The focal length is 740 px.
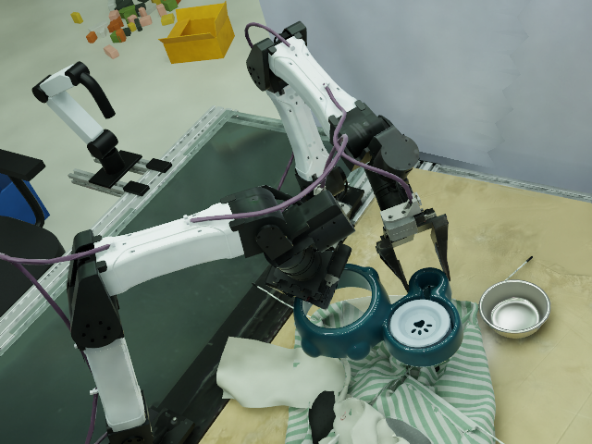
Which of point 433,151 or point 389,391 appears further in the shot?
point 433,151

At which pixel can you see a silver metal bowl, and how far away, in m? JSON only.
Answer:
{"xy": [511, 313], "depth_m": 1.296}

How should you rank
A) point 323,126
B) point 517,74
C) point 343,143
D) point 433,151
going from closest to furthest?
point 343,143
point 323,126
point 517,74
point 433,151

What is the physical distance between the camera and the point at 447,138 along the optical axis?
5.343 ft

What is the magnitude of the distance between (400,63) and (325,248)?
2.226 feet

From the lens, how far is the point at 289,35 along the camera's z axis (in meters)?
1.26

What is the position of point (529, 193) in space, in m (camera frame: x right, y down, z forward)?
(0.471, -0.057, 1.498)

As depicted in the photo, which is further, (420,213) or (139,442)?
(139,442)

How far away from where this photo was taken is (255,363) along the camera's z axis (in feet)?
4.33

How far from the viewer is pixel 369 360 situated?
126.4 cm

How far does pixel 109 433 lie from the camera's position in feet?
3.62

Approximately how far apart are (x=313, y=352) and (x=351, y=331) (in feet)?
0.25

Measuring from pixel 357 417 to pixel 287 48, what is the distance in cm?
60.5

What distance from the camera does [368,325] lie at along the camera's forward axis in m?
1.10

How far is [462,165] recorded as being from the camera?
1662mm

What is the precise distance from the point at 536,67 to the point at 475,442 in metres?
0.70

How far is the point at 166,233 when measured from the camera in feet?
3.09

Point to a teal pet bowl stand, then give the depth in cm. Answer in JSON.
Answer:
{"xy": [335, 345], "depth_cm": 110.7}

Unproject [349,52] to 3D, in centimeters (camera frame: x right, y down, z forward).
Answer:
(11.5, -36.8, 161.0)
